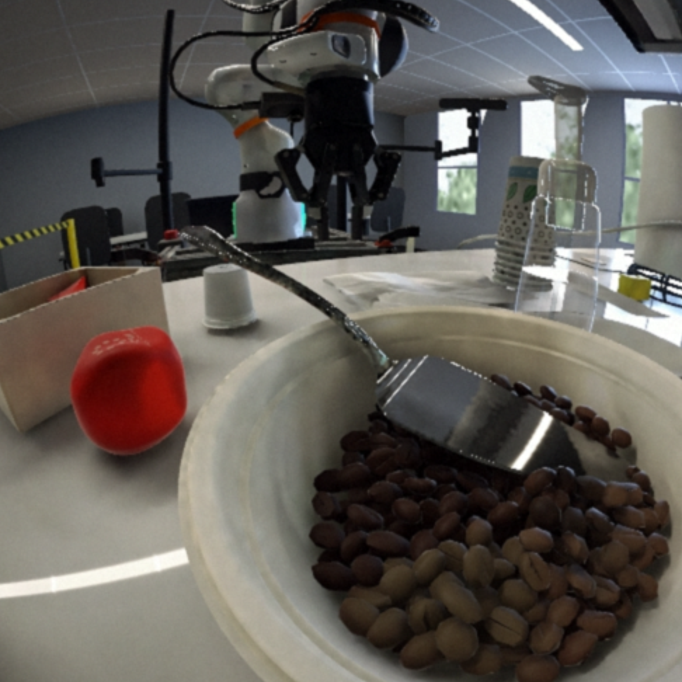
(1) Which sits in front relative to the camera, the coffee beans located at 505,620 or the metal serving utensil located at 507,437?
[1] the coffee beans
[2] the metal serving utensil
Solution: [1]
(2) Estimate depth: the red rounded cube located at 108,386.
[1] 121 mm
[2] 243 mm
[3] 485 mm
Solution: [1]
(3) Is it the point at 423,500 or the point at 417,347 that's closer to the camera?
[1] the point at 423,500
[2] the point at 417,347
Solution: [1]
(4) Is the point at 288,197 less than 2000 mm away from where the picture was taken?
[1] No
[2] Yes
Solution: [2]
